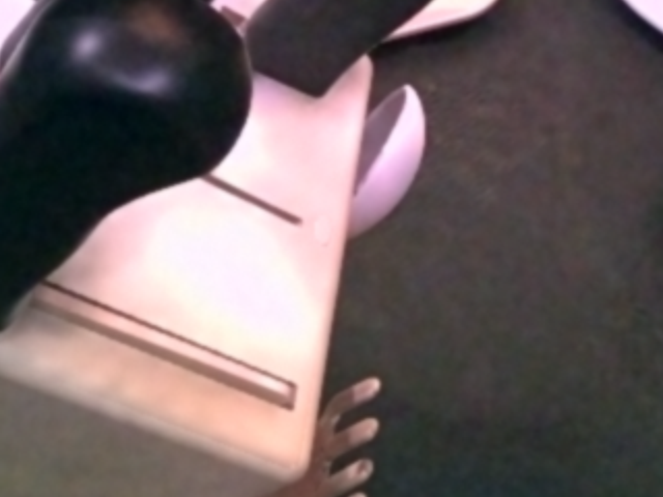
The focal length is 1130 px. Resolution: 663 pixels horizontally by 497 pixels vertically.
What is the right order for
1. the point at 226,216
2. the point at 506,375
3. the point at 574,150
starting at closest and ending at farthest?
the point at 226,216, the point at 506,375, the point at 574,150

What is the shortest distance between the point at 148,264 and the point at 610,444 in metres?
0.148

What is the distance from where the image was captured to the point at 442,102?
0.306 m

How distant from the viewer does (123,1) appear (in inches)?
3.30

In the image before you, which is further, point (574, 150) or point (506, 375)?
point (574, 150)

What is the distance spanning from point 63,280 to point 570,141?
19.2 centimetres

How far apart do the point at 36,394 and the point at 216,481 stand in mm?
28

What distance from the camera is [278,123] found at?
164 mm

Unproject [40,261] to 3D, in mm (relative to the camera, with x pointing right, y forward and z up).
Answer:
(-27, 107, -1)

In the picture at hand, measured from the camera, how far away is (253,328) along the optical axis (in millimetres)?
149

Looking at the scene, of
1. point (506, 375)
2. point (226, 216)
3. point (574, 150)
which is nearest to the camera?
point (226, 216)

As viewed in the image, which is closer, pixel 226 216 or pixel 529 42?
pixel 226 216

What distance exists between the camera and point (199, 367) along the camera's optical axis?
0.462ft

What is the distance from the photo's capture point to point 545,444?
25.7 cm

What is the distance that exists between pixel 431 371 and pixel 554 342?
0.030 metres

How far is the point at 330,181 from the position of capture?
0.165 meters

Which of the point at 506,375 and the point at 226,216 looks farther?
the point at 506,375

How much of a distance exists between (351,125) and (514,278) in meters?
0.118

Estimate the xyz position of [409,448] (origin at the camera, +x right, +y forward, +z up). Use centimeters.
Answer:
(1.7, 25.6, -4.5)

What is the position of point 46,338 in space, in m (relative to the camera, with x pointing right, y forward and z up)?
(-0.033, 0.133, -0.010)

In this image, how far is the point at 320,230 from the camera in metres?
0.161

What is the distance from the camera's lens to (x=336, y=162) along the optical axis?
167mm

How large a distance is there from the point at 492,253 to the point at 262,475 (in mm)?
147
